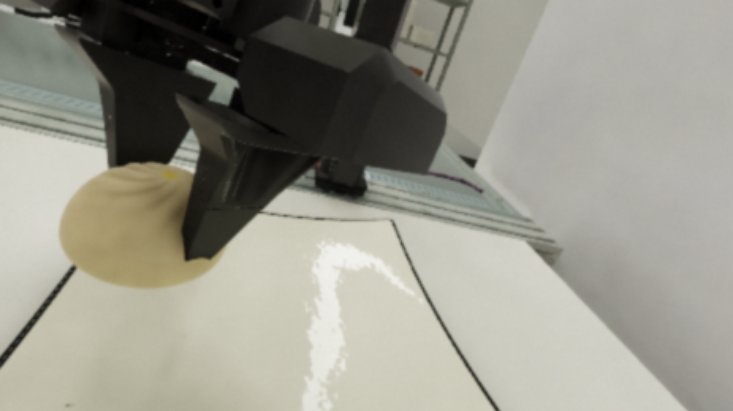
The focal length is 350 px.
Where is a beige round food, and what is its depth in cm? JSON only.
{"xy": [133, 233], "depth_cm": 12.6}
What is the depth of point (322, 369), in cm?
18.9
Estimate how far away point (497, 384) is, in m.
0.226
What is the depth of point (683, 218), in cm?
35.1
